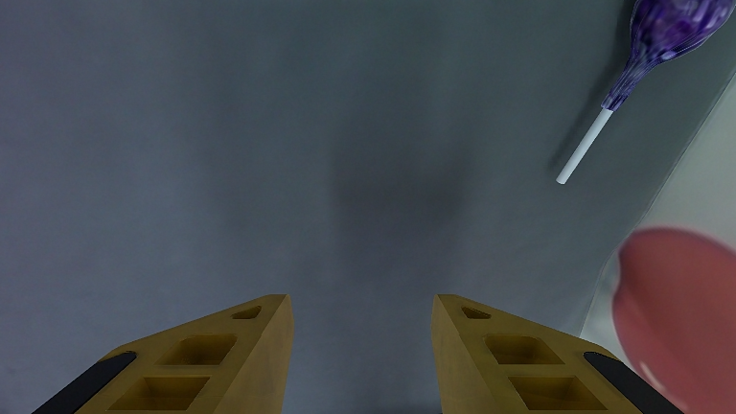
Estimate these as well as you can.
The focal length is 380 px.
distance the surface at column 290, row 9 and the purple round lollipop at pixel column 662, row 40 Answer: 11.6 cm
How much is the distance from the surface at column 595, row 60 to the surface at column 534, row 266? Answer: 10.3 cm or so.
Between the surface at column 591, row 191 and the purple round lollipop at pixel column 662, row 40, which is at greater depth? Answer: the surface at column 591, row 191
Does the surface at column 34, row 195 lie beyond 30 cm of the camera? Reply YES or NO. Answer: NO
Tell me which of the surface at column 290, row 9 and the surface at column 500, row 256 sits nearer to the lens. Answer: The surface at column 290, row 9 is in front.
